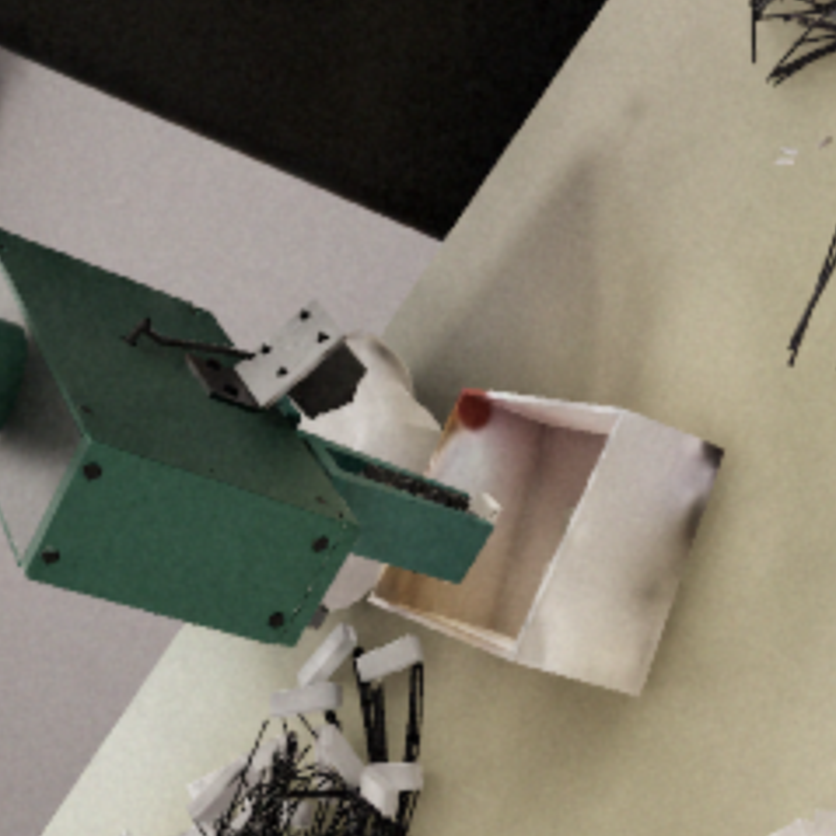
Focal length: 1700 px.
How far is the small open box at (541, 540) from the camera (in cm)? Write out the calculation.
True span ≈ 9.1 cm
Opposite edges: (501, 657), (588, 406)
Apparent span = √((588 - 501)² + (657 - 406)²) = 266 px
Distance from the camera = focal length × true span / apparent span = 1700 × 9.1 / 266 = 58.2 cm
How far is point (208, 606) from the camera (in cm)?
47.8
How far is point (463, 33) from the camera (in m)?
0.726
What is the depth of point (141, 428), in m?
0.460
